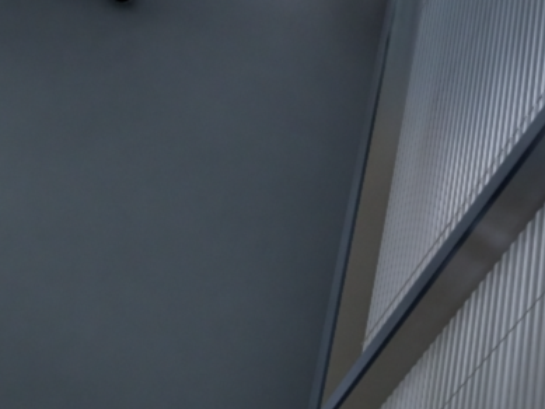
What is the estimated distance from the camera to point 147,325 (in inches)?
94.35

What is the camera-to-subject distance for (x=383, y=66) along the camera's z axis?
9.120 feet

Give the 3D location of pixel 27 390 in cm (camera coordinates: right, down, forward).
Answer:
(-37.6, 28.5, 227.2)

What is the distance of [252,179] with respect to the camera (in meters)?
2.619

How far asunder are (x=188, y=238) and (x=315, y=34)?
562mm

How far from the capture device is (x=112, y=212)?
2.496 metres

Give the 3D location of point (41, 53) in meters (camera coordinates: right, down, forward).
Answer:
(-0.413, -0.269, 2.636)

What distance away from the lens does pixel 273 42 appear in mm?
2812

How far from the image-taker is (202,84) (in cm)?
270.5

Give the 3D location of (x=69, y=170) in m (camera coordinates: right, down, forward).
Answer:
(-0.346, -0.058, 2.517)

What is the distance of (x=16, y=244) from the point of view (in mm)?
2406

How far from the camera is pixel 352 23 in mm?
2899

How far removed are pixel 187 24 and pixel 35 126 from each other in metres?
0.394

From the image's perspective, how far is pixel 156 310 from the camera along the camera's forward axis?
7.929 feet
